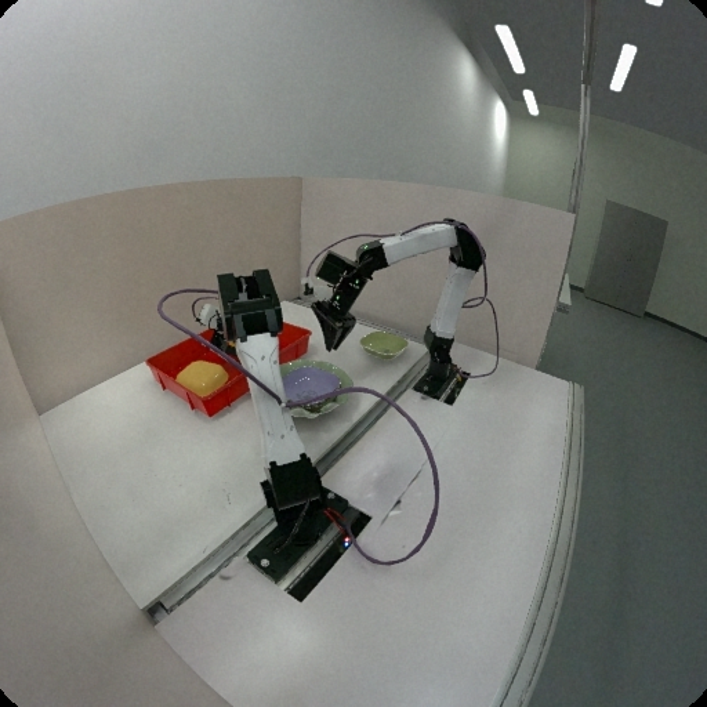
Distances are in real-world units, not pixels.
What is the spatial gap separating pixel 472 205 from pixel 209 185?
0.86 m

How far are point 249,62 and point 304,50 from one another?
345 millimetres

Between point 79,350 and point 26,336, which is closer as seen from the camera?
point 26,336

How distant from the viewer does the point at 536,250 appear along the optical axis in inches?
35.53

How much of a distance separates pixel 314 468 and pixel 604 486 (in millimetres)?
1897

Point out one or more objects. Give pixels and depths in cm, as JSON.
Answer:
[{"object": "green dish", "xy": [379, 340], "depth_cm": 115.9}]

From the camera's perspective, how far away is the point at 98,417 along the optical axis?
27.52 inches

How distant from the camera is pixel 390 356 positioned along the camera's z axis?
40.62 inches

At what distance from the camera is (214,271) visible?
109.2cm

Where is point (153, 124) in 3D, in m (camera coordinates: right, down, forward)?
(-0.638, -0.731, 0.766)

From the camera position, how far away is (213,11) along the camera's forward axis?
675 mm

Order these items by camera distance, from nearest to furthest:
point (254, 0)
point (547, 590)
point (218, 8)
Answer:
point (547, 590)
point (218, 8)
point (254, 0)

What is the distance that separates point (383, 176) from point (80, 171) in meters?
1.76

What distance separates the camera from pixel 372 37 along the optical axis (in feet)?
4.42

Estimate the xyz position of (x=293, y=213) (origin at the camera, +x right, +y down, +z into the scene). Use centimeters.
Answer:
(-25.3, -59.0, 131.5)

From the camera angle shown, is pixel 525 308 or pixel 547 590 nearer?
pixel 547 590

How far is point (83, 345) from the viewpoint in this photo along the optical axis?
2.456 ft

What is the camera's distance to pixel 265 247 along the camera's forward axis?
126.0cm
